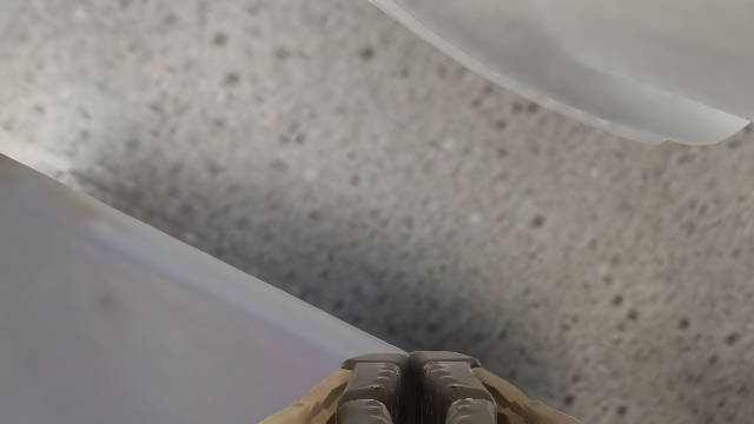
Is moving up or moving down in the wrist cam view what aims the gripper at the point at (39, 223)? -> up
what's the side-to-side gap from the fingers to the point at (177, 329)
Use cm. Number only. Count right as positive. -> -6.1
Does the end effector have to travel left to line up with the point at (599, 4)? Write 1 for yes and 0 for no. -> 0
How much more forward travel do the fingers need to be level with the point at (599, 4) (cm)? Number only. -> 23.4
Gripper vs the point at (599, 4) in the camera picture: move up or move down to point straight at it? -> up
